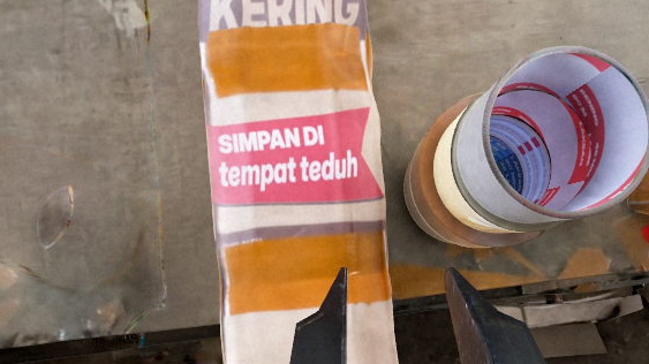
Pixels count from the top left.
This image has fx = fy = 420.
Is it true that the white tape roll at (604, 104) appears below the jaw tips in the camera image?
no

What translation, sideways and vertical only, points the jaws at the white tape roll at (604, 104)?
right by 11.7 centimetres; up by 2.7 centimetres

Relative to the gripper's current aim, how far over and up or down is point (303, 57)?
left by 4.5 centimetres; up by 4.0 centimetres

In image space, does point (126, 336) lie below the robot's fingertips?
yes

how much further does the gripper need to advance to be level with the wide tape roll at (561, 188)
13.2 centimetres

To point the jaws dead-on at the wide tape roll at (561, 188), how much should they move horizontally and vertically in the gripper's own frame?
right by 11.9 centimetres; down by 3.2 centimetres

